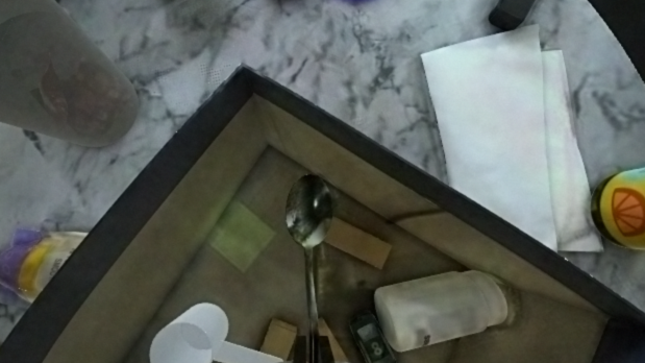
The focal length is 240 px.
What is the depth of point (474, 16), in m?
0.26
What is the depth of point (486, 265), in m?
0.20
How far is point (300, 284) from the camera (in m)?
0.23
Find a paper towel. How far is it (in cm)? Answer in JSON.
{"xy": [576, 193], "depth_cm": 25.1}
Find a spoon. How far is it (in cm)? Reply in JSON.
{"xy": [304, 220], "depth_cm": 16.1}
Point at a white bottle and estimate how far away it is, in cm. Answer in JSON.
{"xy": [436, 311], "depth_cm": 18.5}
